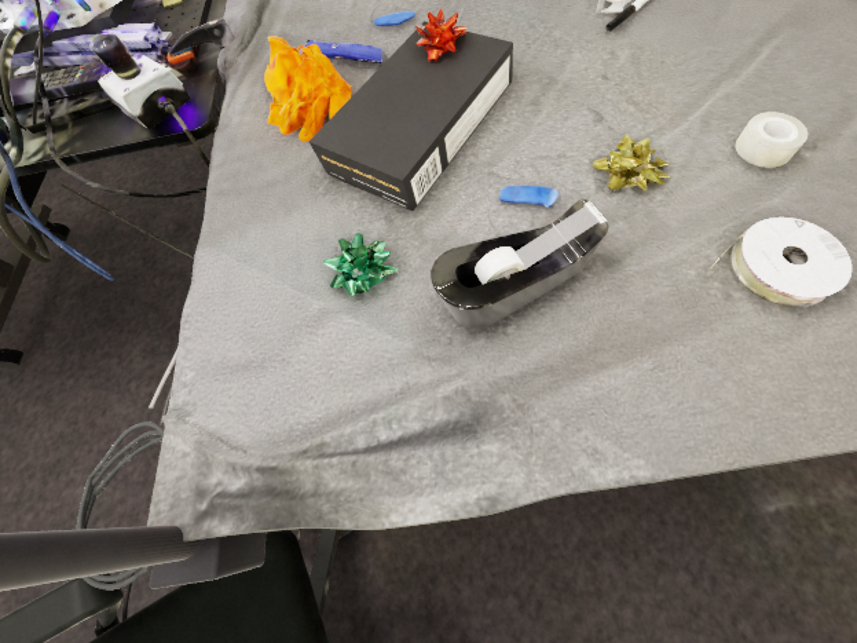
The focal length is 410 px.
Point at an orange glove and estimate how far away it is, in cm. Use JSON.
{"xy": [292, 108], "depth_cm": 54.6}
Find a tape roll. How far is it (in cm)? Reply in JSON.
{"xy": [490, 270], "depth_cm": 34.3}
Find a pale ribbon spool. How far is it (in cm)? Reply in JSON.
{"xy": [776, 284], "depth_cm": 34.7}
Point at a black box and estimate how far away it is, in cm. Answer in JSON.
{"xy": [418, 119], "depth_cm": 45.1}
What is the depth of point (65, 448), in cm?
113.4
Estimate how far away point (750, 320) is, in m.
0.357
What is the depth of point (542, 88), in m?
0.532
